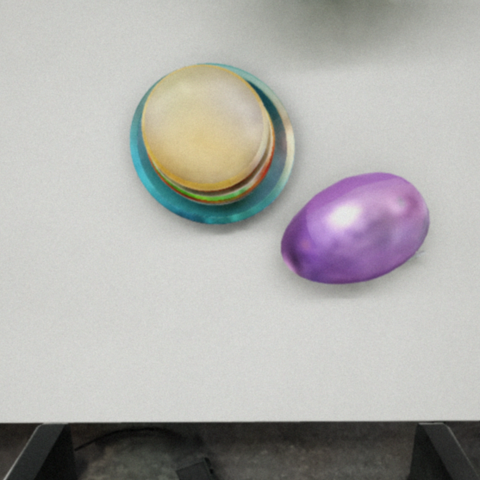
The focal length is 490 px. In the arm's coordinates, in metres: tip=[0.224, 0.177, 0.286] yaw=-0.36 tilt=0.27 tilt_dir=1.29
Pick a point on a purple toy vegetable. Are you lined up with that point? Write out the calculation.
Purple toy vegetable: at (362, 219)
Where the gripper would land: (247, 314)
Offset right in the picture ~ 0.059 m
Offset up in the picture ~ 0.060 m
Picture right, in the arm's axes = (cos(yaw), sin(yaw)) = (cos(-0.36), sin(-0.36)) = (0.936, -0.352)
Picture up, in the arm's axes = (-sin(yaw), cos(yaw)) = (0.352, 0.936)
Move = offset right * picture right + offset up * picture up = 0.059 * (0.936, -0.352) + 0.060 * (0.352, 0.936) = (0.076, 0.035) m
New position = tip + move = (0.224, 0.177) + (0.076, 0.035) = (0.300, 0.212) m
Distance to move = sqrt(0.076**2 + 0.035**2) = 0.084 m
Lined up (within 0.02 m)? 0.084 >= 0.02, so no
